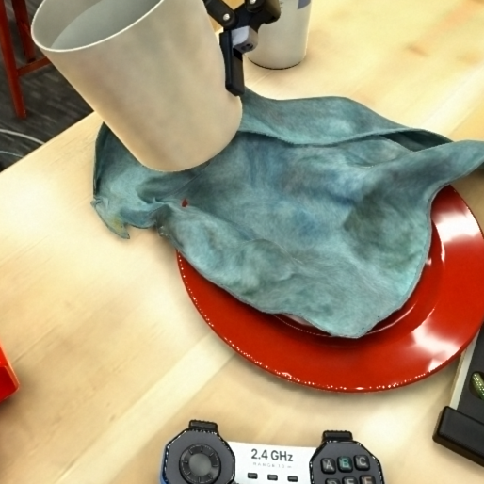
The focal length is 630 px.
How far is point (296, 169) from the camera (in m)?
0.57
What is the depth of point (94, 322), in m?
0.51
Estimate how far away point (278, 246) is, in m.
0.50
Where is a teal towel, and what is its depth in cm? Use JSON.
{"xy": [346, 230], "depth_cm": 54.9}
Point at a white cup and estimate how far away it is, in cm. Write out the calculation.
Position in the image: (164, 87)
Edge pixels: (75, 89), (214, 33)
Size in pixels = √((214 − 75)² + (89 − 33)²) = 150 px
True size ≈ 8.7 cm
Distance from the camera = focal length × true size ÷ size in pixels = 630 × 8.7 ÷ 150 = 36.5 cm
